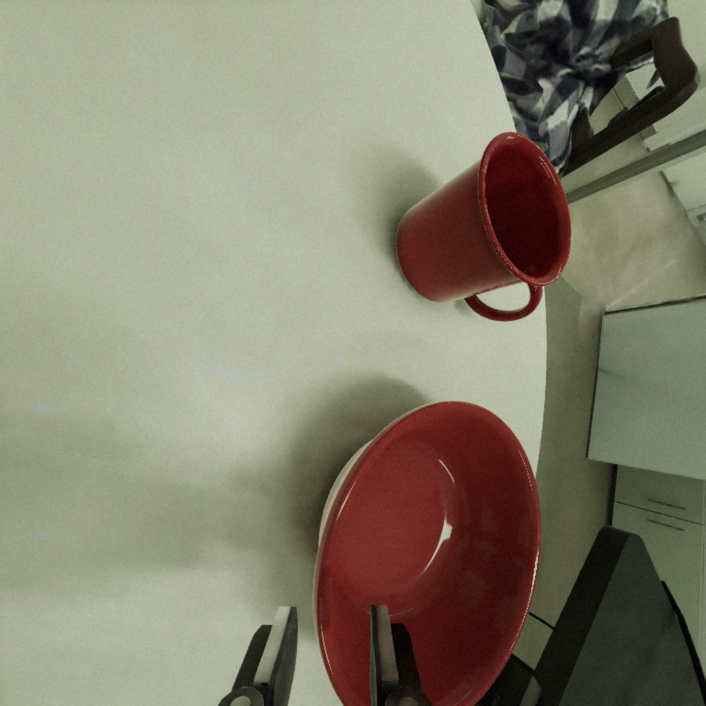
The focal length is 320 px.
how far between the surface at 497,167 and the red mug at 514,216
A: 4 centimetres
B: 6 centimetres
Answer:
A
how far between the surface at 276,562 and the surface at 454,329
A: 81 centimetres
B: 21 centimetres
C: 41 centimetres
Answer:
B
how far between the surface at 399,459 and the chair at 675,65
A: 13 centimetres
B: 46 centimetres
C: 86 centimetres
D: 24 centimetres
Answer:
C
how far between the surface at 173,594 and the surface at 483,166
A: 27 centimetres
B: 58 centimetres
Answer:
A
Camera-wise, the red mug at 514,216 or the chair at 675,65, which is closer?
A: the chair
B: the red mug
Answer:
B
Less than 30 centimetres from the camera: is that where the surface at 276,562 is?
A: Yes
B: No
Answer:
A
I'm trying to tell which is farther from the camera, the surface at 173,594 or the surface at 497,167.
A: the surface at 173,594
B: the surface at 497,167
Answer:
B
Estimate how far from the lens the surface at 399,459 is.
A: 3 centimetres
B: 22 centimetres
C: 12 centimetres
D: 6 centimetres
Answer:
B
